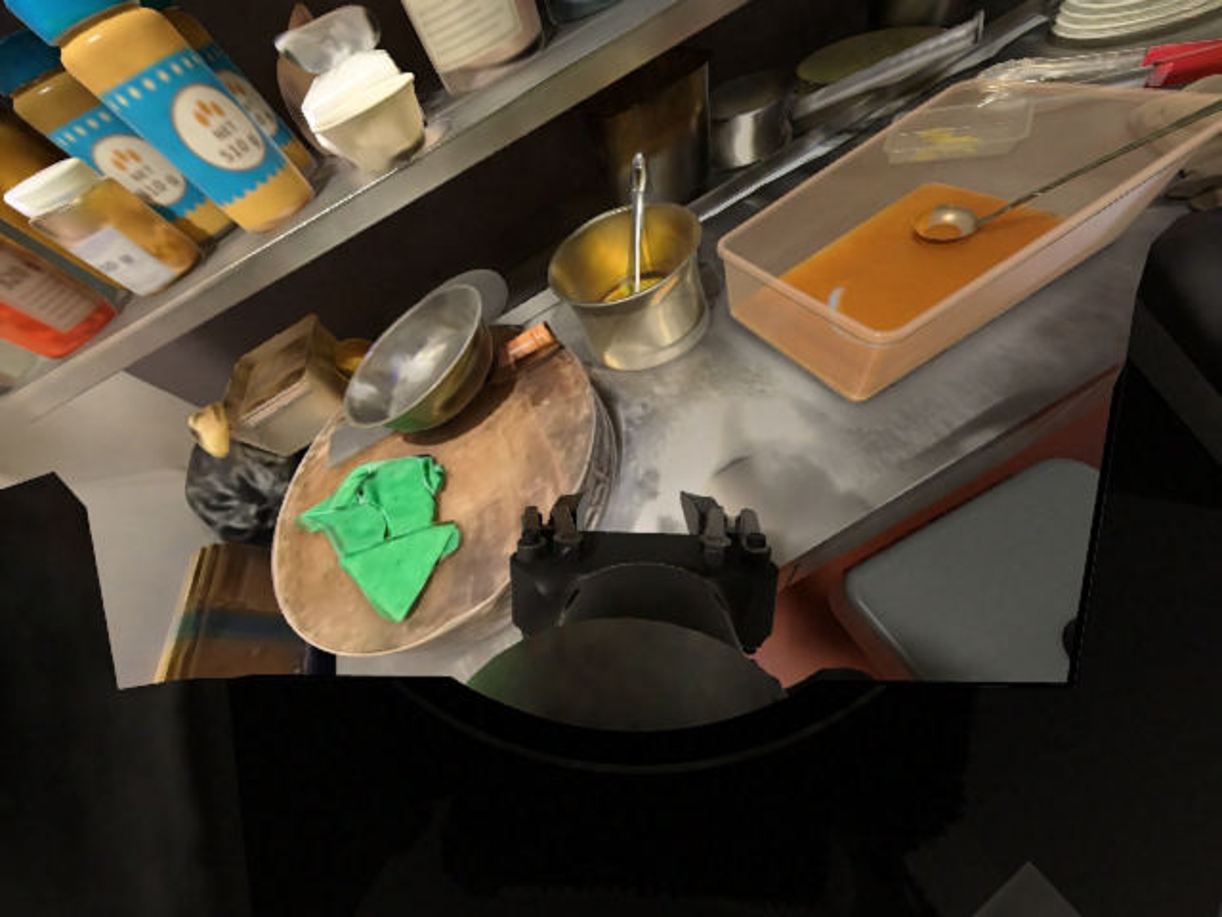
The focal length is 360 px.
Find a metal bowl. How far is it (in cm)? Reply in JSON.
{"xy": [407, 358], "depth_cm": 48.4}
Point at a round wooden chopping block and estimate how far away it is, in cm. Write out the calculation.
Pixel: (510, 438)
Edge pixels: (271, 567), (616, 464)
Size in the image = √((616 − 271)² + (567 − 464)²) = 360 px
True size ≈ 41.0 cm
Depth = focal length × true size / size in the image = 360 × 41.0 / 360 = 41.0 cm
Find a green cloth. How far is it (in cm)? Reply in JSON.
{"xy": [384, 533], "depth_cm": 37.3}
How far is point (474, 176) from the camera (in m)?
0.695
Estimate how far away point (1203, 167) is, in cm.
37.7
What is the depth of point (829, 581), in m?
0.996
